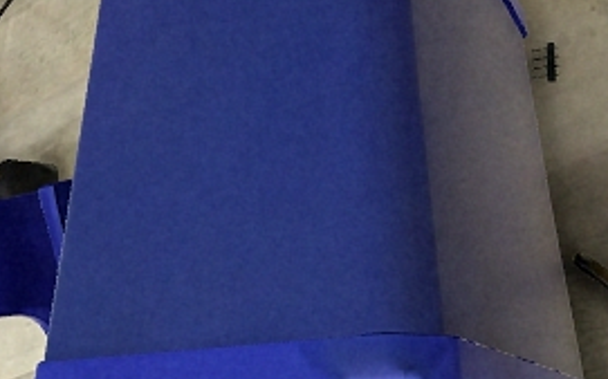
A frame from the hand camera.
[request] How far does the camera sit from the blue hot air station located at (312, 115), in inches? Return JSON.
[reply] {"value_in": 4.9}
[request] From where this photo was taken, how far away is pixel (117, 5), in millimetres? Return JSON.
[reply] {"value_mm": 171}
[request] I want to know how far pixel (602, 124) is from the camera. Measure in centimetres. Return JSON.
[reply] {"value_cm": 23.4}
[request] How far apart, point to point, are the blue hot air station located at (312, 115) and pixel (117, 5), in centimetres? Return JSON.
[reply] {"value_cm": 7.8}
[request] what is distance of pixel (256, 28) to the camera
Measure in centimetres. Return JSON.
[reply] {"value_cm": 14.0}
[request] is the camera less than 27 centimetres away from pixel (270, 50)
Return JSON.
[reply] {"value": true}
